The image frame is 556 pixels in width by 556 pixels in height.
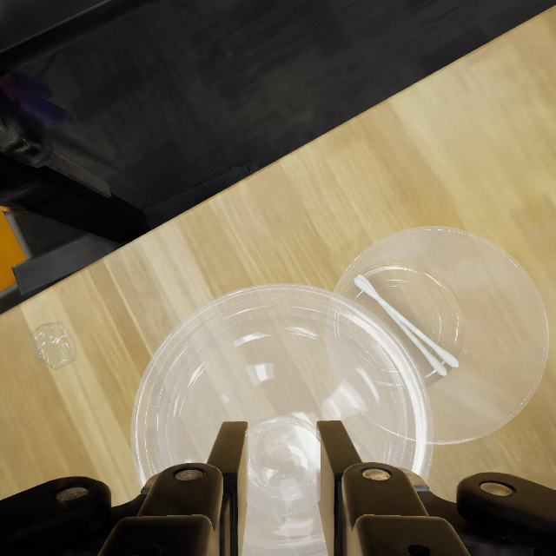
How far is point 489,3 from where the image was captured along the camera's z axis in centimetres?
102.6

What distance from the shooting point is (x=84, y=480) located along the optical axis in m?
0.07

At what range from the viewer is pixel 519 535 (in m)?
0.06

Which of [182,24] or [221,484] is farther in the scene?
[182,24]

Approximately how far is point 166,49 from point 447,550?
1240mm

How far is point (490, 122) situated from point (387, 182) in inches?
2.94

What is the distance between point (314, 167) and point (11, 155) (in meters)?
0.24

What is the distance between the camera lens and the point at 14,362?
29.3 cm

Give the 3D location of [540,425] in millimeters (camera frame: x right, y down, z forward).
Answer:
(157, 88, 261)

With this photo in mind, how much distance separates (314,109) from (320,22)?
220 mm

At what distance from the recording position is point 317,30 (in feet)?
3.47

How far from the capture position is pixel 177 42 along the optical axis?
3.573 ft

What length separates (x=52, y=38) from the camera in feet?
0.94

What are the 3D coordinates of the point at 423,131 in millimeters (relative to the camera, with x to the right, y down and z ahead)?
(93, -94, 279)

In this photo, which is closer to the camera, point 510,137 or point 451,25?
point 510,137

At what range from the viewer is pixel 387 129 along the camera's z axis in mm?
281

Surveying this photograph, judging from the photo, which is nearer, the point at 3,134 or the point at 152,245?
the point at 152,245
